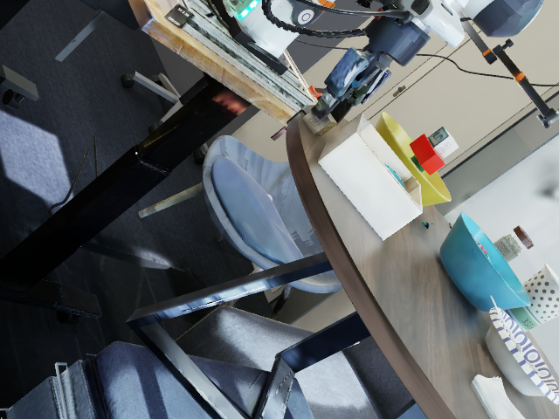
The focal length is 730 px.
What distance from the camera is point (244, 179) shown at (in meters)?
2.641

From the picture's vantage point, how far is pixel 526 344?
1075 mm

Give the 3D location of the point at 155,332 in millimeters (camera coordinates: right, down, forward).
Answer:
(-201, 198, 1171)

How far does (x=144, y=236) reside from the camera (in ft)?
8.793

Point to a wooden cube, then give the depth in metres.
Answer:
(309, 118), 0.980 metres

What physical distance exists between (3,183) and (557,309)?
1654 millimetres

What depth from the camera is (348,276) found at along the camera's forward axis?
0.761 metres

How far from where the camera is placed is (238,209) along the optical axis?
2479 mm

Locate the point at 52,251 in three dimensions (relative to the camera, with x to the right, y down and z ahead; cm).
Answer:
(-52.6, 9.8, 168.3)

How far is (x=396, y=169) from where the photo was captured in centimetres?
101.7

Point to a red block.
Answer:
(423, 152)

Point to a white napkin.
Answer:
[495, 392]

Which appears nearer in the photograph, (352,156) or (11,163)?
(352,156)

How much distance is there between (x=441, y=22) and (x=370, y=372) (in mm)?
1711

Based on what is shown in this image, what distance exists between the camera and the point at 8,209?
7.008ft

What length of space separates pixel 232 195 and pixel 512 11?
1.633 metres

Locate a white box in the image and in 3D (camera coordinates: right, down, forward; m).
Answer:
(362,157), at (0.102, -0.064, 0.890)

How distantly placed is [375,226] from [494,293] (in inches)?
10.68

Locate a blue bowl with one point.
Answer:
(473, 284)

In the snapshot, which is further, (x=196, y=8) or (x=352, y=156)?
(x=196, y=8)

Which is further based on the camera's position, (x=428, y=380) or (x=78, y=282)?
(x=78, y=282)

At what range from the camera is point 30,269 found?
5.591 ft
